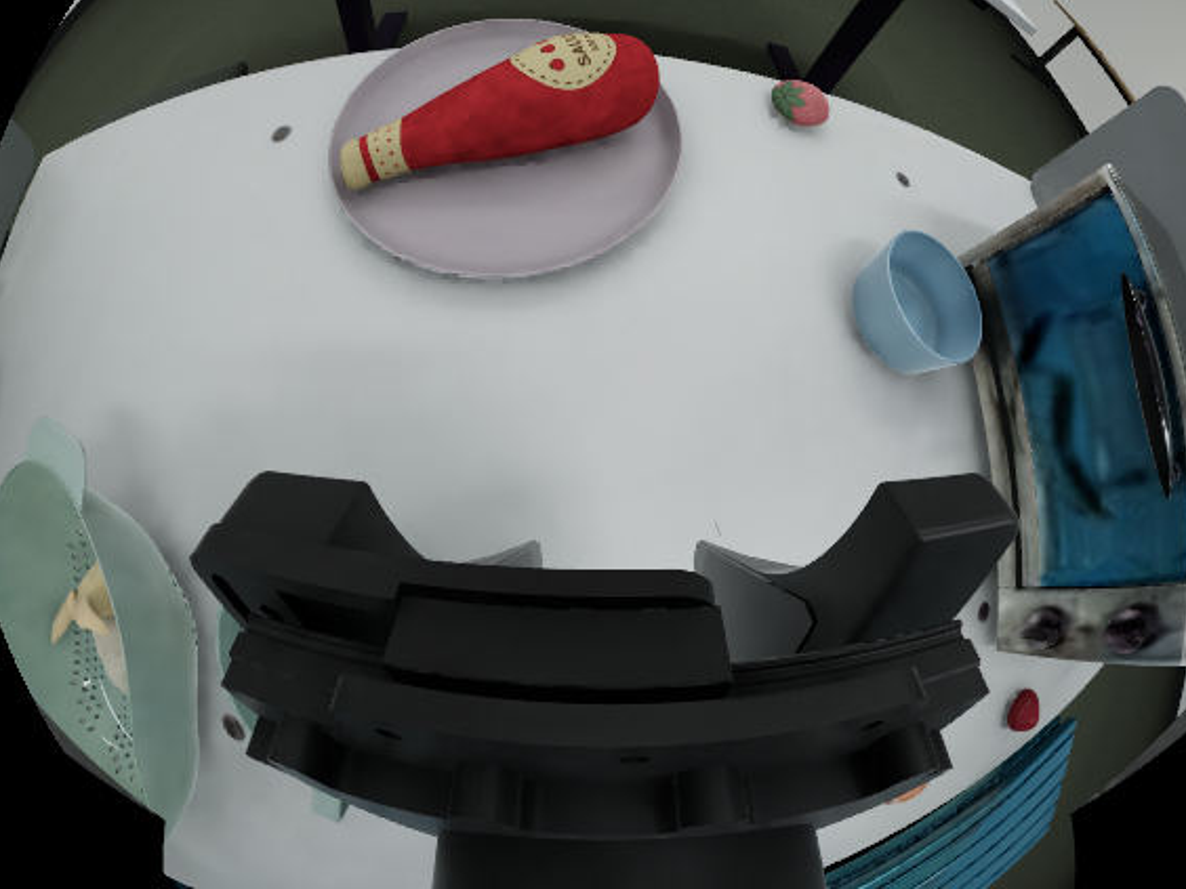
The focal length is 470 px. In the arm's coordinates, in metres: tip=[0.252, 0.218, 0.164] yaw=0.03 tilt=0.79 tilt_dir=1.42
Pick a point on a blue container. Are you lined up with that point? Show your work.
Blue container: pixel (913, 284)
Where the gripper would land if lowered vertically: (582, 531)
Offset right in the picture: about 0.285 m
Offset up in the picture: about 0.191 m
Picture right, in the arm's axes = (cos(yaw), sin(yaw)) = (cos(0.03), sin(0.03)) = (1.000, 0.030)
Picture up, in the arm's axes = (-sin(yaw), cos(yaw)) = (-0.030, 1.000)
Move = offset right * picture right + offset up * picture up = 0.285 * (1.000, 0.030) + 0.191 * (-0.030, 1.000) = (0.279, 0.200) m
New position = tip + move = (0.252, 0.218) + (0.279, 0.200) = (0.531, 0.418) m
Distance to move = sqrt(0.279^2 + 0.200^2) = 0.343 m
Lined up (within 0.02 m)? 0.343 >= 0.02, so no
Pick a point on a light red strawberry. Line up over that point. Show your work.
Light red strawberry: pixel (808, 104)
Where the gripper would land if lowered vertically: (582, 531)
Offset right in the picture: about 0.188 m
Offset up in the picture: about 0.353 m
Picture right, in the arm's axes = (cos(yaw), sin(yaw)) = (cos(0.03), sin(0.03)) = (1.000, 0.030)
Picture up, in the arm's axes = (-sin(yaw), cos(yaw)) = (-0.030, 1.000)
Move = offset right * picture right + offset up * picture up = 0.188 * (1.000, 0.030) + 0.353 * (-0.030, 1.000) = (0.177, 0.359) m
New position = tip + move = (0.252, 0.218) + (0.177, 0.359) = (0.429, 0.577) m
Distance to move = sqrt(0.177^2 + 0.359^2) = 0.400 m
Lined up before the move (within 0.02 m)? 0.400 >= 0.02, so no
